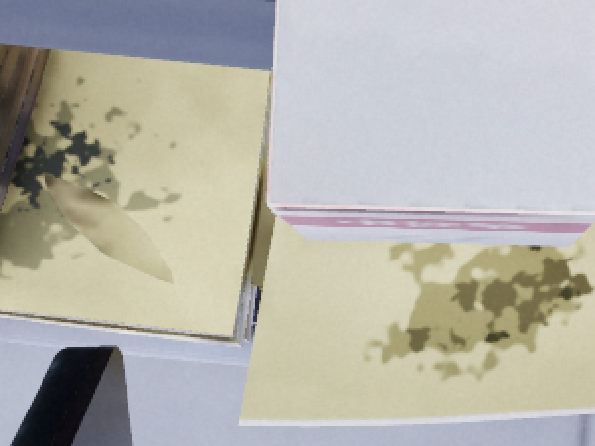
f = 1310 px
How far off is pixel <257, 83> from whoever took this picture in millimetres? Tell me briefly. I'd estimate 646 millimeters.
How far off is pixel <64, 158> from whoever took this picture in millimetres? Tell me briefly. I'd estimate 648 millimeters.
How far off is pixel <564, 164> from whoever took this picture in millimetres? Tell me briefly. I'd estimate 159 millimeters.
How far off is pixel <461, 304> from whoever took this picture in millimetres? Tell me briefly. I'd estimate 614 millimeters.
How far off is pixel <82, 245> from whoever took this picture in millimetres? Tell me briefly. I'd estimate 638 millimeters.
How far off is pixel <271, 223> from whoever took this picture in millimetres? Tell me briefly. I'd estimate 639 millimeters.
